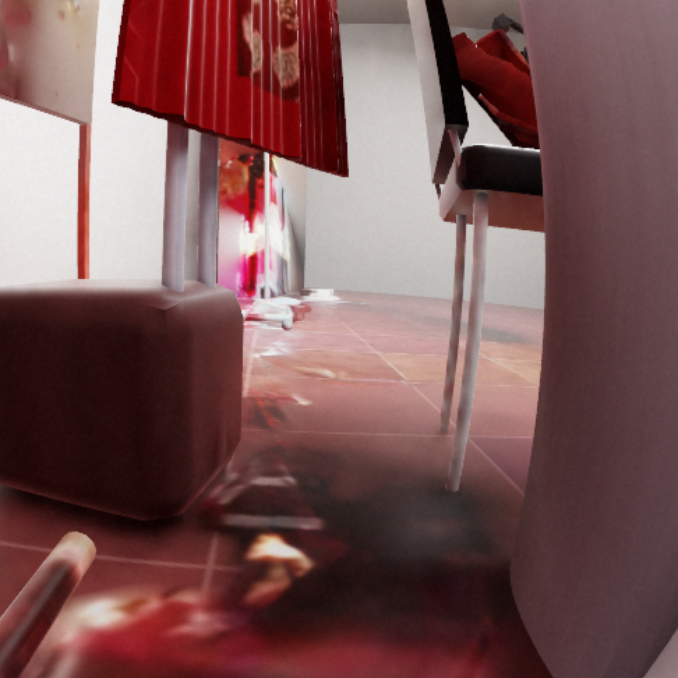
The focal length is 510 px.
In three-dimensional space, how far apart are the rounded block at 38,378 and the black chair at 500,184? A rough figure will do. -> about 55 cm
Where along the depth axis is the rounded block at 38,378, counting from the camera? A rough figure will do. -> about 44 cm
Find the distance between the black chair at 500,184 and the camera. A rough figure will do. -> about 56 cm
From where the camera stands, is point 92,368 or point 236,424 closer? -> point 92,368
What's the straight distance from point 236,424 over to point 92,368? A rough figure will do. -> about 23 cm
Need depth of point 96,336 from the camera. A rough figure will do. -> about 43 cm
